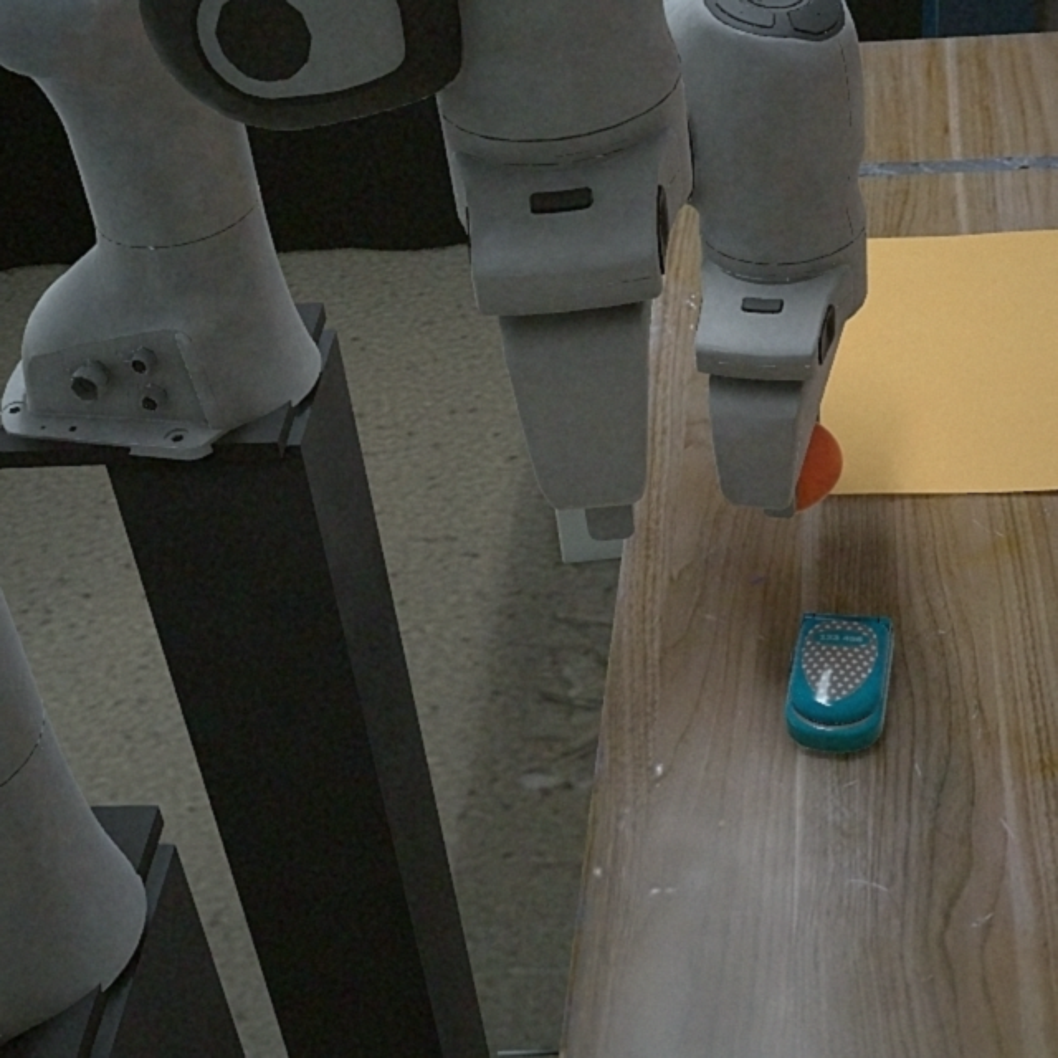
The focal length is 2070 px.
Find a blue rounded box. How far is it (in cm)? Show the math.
Pixel: (855, 695)
Edges: (790, 678), (887, 687)
Apparent span = √((887 - 790)² + (687 - 678)²) = 97 px
Real span ≈ 5.3 cm
Distance = focal length · real span / apparent span = 2070 · 5.3 / 97 = 113.1 cm
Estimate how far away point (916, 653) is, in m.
1.16
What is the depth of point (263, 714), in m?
1.56
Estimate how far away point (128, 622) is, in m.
2.64
